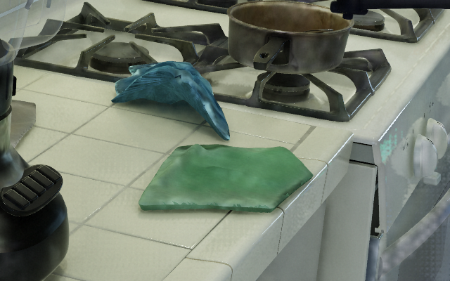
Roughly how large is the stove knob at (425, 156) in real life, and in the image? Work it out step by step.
True span: about 5.1 cm
Opposite edges: (425, 137), (425, 176)
Apparent span = 176 - 137 = 39 px
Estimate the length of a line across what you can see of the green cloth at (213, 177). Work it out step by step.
True span: about 16.2 cm
Opposite edges: (154, 176), (309, 179)
Apparent span = sqrt((309 - 154)^2 + (179 - 176)^2) = 155 px
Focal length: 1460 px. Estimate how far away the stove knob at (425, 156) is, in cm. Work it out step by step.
Depth = focal length * true span / apparent span = 1460 * 5.1 / 39 = 190.9 cm
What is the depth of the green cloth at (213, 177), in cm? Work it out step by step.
Depth = focal length * true span / apparent span = 1460 * 16.2 / 155 = 152.6 cm
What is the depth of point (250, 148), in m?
1.57
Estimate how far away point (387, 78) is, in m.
1.93
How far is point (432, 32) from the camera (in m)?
2.17
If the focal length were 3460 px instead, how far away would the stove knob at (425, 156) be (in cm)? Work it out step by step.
Depth = focal length * true span / apparent span = 3460 * 5.1 / 39 = 452.5 cm
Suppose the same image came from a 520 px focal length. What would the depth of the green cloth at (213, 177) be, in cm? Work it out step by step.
Depth = focal length * true span / apparent span = 520 * 16.2 / 155 = 54.3 cm
